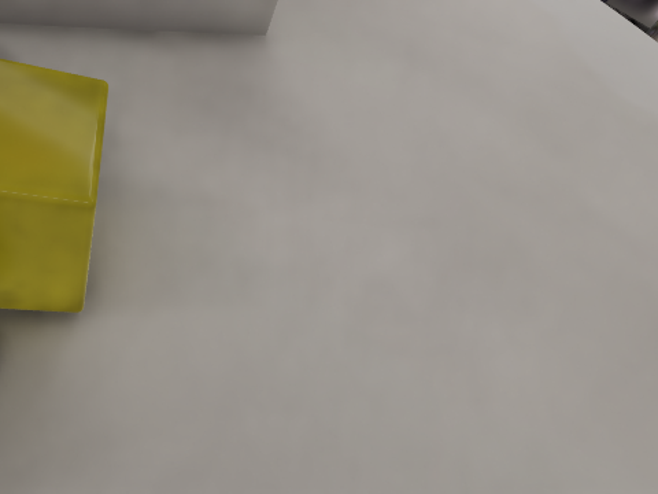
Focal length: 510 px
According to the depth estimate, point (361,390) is 172 mm from the camera.
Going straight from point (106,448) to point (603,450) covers 177 mm.
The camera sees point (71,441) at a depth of 125 mm.
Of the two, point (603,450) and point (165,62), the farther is point (165,62).
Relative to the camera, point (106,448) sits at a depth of 128 mm.
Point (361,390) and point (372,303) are 38 mm apart.
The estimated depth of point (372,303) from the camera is 199 mm.
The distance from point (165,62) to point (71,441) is 185 mm.
